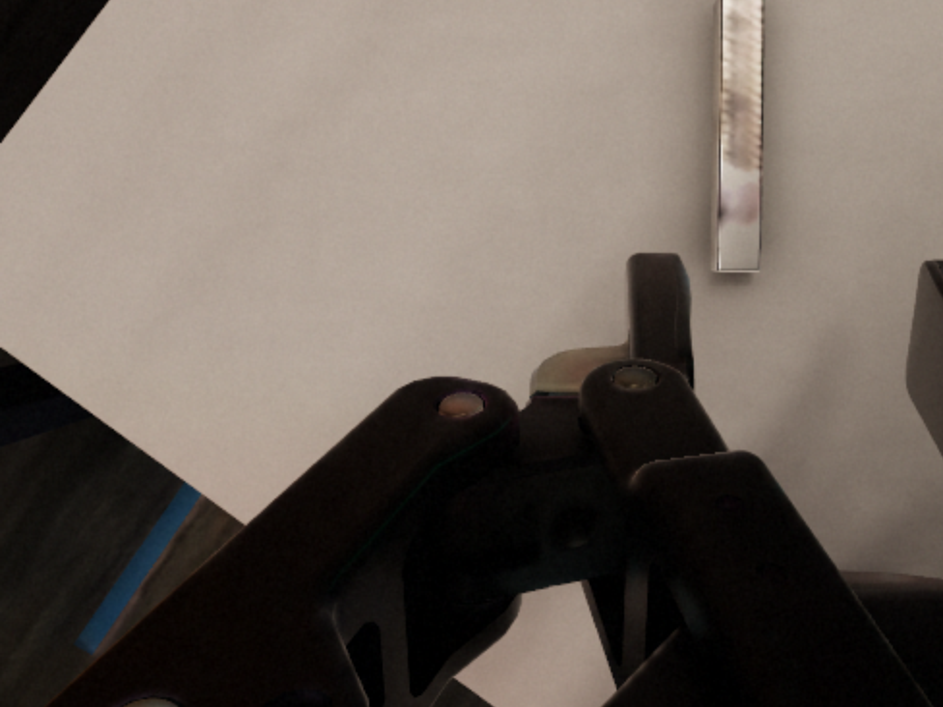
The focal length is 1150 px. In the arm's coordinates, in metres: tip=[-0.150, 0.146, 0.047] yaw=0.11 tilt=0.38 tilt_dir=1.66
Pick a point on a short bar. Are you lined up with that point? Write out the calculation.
Short bar: at (735, 197)
Where the gripper would land: (724, 297)
Gap right in the picture ~ 0.000 m
Gap up in the picture ~ 0.021 m
Picture right, in the arm's axes = (cos(yaw), sin(yaw)) = (cos(0.11), sin(0.11)) = (0.994, 0.110)
Picture up, in the arm's axes = (-sin(yaw), cos(yaw)) = (-0.110, 0.994)
Move = gap right * picture right + gap up * picture up = 0.000 * (0.994, 0.110) + 0.021 * (-0.110, 0.994) = (-0.002, 0.021) m
Goal = tip + move = (-0.150, 0.146) + (-0.002, 0.021) = (-0.152, 0.167) m
Length of the move = sqrt((-0.002)**2 + 0.021**2) = 0.021 m
Lined up (within 0.02 m)? 0.021 >= 0.02, so no
